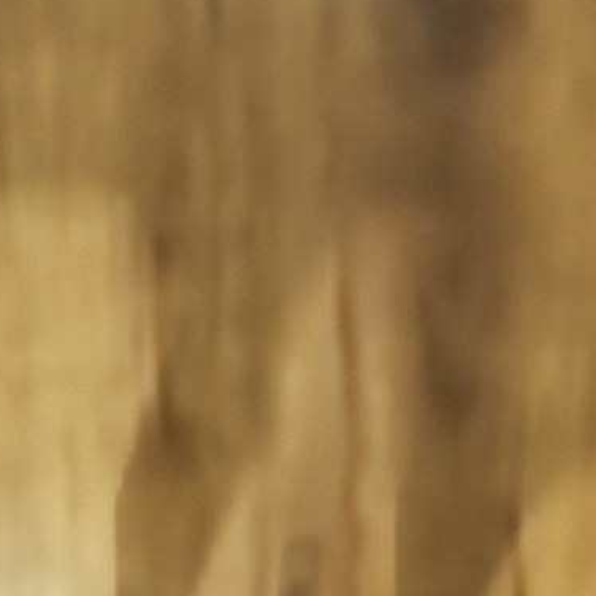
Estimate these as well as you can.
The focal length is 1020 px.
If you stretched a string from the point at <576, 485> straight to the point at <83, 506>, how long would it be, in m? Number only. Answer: 0.065
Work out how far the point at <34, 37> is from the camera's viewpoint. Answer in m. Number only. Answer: 0.124
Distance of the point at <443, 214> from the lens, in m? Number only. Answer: 0.132
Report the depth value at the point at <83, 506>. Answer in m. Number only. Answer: 0.134
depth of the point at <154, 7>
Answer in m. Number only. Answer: 0.125
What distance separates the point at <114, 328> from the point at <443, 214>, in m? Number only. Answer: 0.045
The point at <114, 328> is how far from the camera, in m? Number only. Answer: 0.131
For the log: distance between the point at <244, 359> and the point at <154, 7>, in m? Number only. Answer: 0.046
